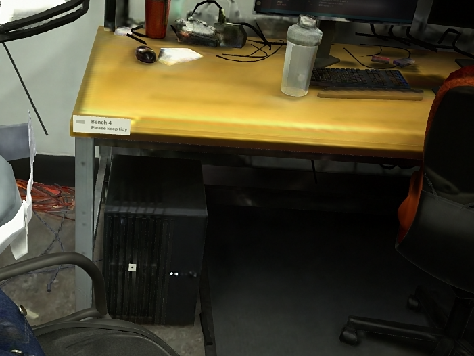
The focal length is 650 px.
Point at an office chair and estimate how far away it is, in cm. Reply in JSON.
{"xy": [464, 145], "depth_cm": 154.9}
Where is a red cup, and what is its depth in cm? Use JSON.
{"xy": [154, 17], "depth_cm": 231.8}
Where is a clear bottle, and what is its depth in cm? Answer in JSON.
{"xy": [299, 51], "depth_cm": 189.8}
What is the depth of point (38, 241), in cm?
252.1
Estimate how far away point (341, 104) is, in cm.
194.9
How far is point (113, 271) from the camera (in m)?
2.019
